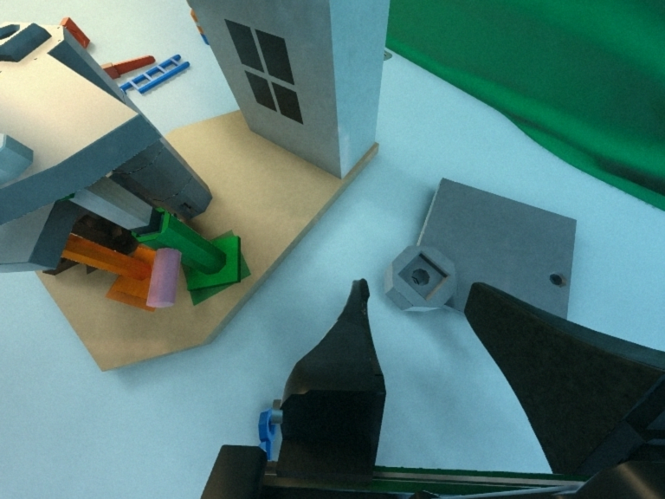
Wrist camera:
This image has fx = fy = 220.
[request] How much more forward travel do the fingers need to be level with point column 649, row 302? I need it in centimetres. A rough figure will do. Write numbers in words.
[reply] three centimetres
[request] in gripper-cam coordinates, is point column 649, row 302 an up move or a down move?
[reply] down
[request] What distance lies between point column 199, row 81 and the tips of the gripper? I need it in centimetres. A rough figure will do. Write numbers in words.
[reply] thirty-nine centimetres
